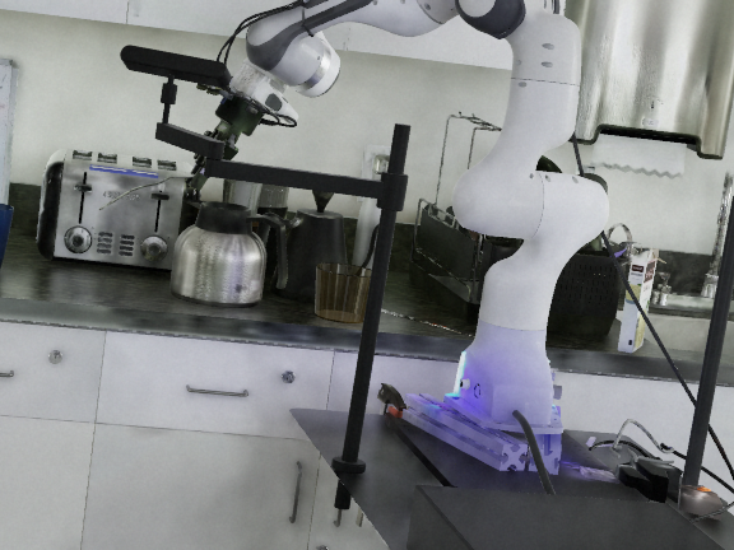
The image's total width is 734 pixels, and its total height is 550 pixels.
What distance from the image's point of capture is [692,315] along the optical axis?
4.164 meters

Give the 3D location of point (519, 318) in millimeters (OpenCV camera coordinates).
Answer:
(240, 69, 3214)

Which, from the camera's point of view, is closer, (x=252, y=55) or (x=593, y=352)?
(x=252, y=55)

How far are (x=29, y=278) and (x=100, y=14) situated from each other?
0.485m

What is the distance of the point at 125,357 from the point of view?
346.2 centimetres

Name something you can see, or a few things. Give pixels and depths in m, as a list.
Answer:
- black dish rack [447, 283]: 4.023 m
- steel coffee carafe [199, 270]: 3.537 m

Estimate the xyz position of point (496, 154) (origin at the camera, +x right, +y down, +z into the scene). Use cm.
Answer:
(20.2, -18.8, 319.1)

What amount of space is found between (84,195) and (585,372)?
96.5 centimetres

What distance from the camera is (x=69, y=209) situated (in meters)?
3.721

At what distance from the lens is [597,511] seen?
2.637m

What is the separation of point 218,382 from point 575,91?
812 millimetres

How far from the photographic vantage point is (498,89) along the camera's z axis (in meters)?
4.124

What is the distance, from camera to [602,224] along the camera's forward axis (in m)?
3.227

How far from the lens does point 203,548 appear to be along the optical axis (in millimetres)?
3557

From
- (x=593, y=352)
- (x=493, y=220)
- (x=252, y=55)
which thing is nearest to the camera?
(x=493, y=220)

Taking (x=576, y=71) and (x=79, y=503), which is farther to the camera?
(x=79, y=503)

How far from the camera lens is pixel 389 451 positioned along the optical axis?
125.90 inches

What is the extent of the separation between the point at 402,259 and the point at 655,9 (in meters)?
0.711
